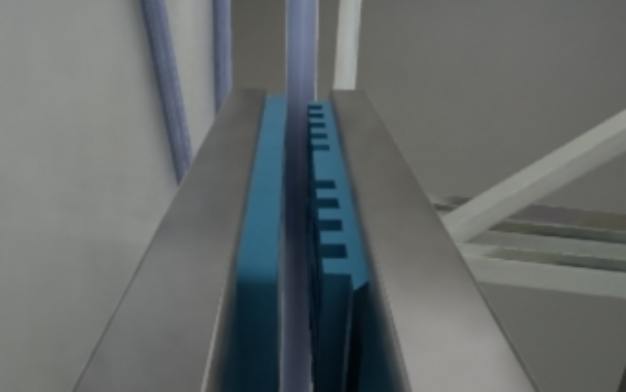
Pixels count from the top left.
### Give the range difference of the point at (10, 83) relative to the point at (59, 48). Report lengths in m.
approximately -0.022 m

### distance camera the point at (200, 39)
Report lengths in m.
approximately 0.302 m

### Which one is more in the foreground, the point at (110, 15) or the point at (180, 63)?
the point at (110, 15)

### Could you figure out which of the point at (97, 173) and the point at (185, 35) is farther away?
the point at (185, 35)

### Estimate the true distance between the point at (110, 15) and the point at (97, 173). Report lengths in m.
approximately 0.065 m

